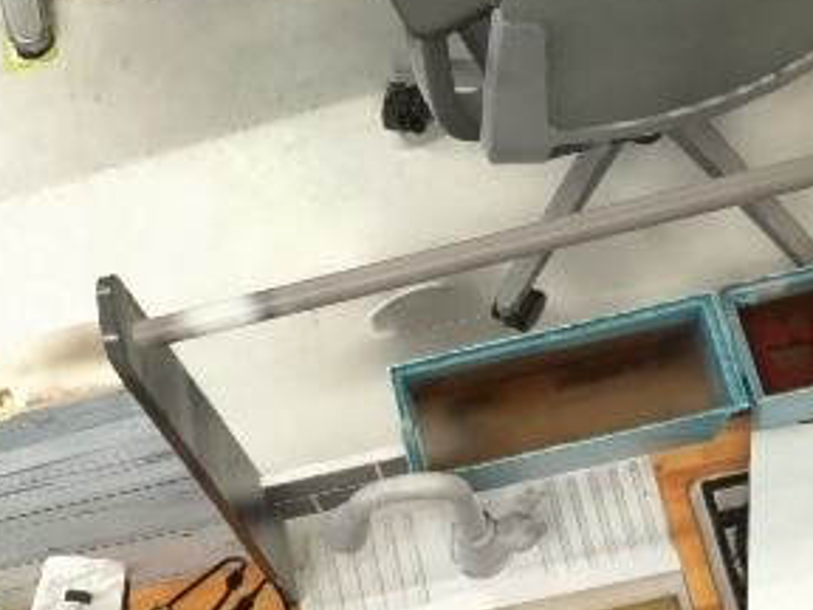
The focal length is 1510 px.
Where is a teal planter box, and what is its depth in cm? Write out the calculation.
Pixel: (664, 357)
Opposite edges: (403, 438), (733, 360)
Apparent size = sqrt((733 - 403)^2 + (438 - 360)^2) = 339 px
Actual size ≈ 26.1 cm
Distance from the camera = focal length * actual size / apparent size = 1510 * 26.1 / 339 = 116.3 cm
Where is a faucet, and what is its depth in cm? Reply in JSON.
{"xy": [461, 501], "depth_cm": 115.0}
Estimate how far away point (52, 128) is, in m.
2.320
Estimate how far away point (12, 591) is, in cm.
133.2
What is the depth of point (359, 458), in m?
1.270
